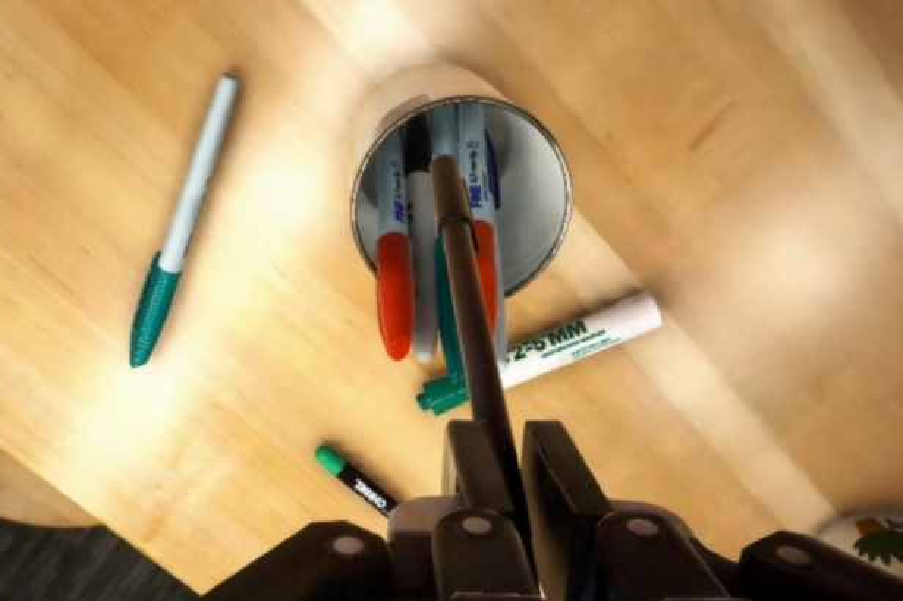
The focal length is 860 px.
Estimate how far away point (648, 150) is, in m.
0.382
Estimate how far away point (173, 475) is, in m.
0.445
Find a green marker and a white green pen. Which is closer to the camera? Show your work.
Green marker: at (359, 487), depth ≈ 43.9 cm
White green pen: at (194, 176), depth ≈ 37.0 cm
Depths: 37.0 < 43.9
Answer: white green pen
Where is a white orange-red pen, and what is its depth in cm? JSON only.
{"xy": [392, 198], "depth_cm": 31.2}
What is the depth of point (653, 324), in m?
0.398
